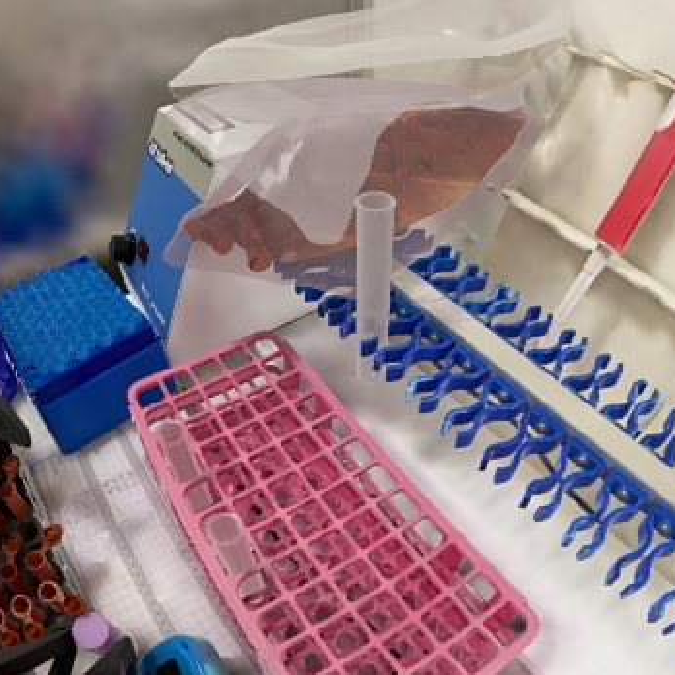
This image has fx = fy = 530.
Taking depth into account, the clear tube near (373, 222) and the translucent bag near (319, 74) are 91 mm apart.
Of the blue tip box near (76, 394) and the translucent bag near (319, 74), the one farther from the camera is the blue tip box.
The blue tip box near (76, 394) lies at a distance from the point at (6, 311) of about 98 mm.
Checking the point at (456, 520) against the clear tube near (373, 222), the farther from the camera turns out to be the point at (456, 520).
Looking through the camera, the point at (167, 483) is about 265 mm away.
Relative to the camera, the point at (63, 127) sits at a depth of 401 mm.
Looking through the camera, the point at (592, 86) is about 314 mm away.
